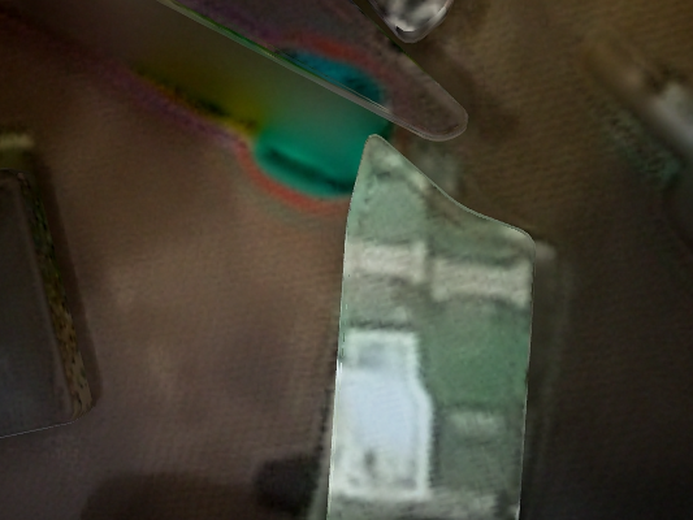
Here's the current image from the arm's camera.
Estimate the distance between the camera and the green circuit board @ (437, 346). (in centimeters) No need to be exact.
14 cm
Checking: how far is the spot at pixel (389, 308) from my camera right now in centimeters? No need to be exact.
14 cm
From the camera, how far is the spot at pixel (496, 447) in centimeters? No need to be exact.
14 cm
Could you estimate how far the spot at pixel (438, 202) is from the camera in centimeters? No need to be exact.
14 cm
Give me the depth of the spot at pixel (433, 497). (in centimeters) No need to be exact.
14 cm
Measure the straight-line distance from the spot at pixel (389, 308) to the spot at pixel (438, 202). (in centimeters) No need to be exact.
2 cm
What depth would a depth sensor at the camera report for the spot at pixel (208, 0) in centimeters? No need to be exact.
15 cm
Please determine how far apart the spot at pixel (433, 497) and the green circuit board @ (437, 346) are. (in centimeters) No need to be exact.
3 cm
